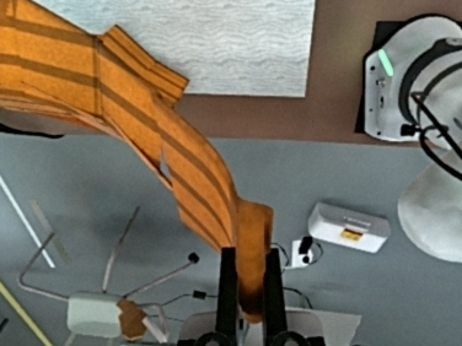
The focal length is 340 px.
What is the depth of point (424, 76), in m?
0.459
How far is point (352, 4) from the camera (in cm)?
55.7
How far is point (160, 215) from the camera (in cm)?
189.3
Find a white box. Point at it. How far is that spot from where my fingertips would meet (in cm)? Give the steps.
Where the fingertips would meet: at (251, 264), depth ≈ 14.1 cm
White box: at (342, 226), depth ≈ 166.3 cm
Ahead = object depth - fingertip depth = 166.3 - 14.1 = 152.2 cm
Right of the fingertips ≈ 47.1 cm
Down from the fingertips ≈ 9.2 cm
Straight-line distance = √(ahead² + right² + down²) = √(152.2² + 47.1² + 9.2²) = 159.6 cm
